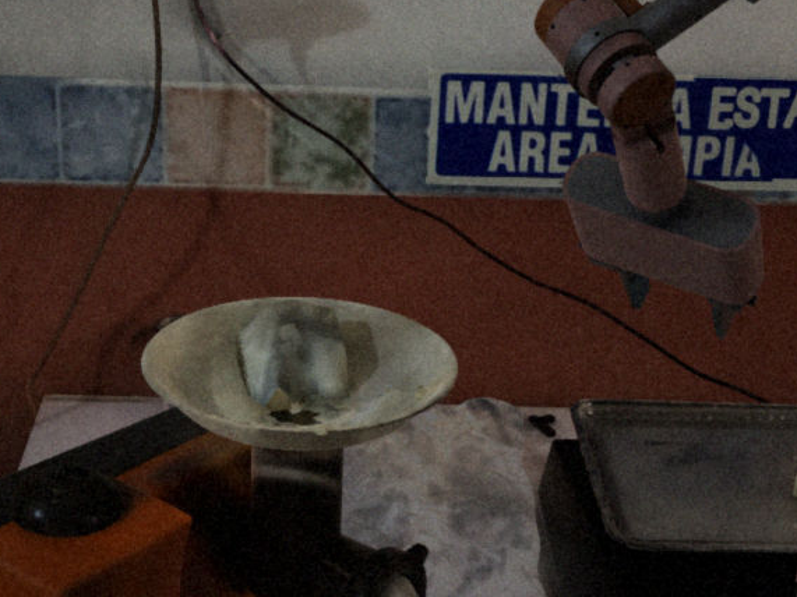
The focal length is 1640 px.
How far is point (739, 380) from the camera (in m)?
1.745
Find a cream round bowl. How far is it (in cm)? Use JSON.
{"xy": [388, 348], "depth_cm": 114.4}
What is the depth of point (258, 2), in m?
1.527
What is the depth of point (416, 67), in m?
1.568
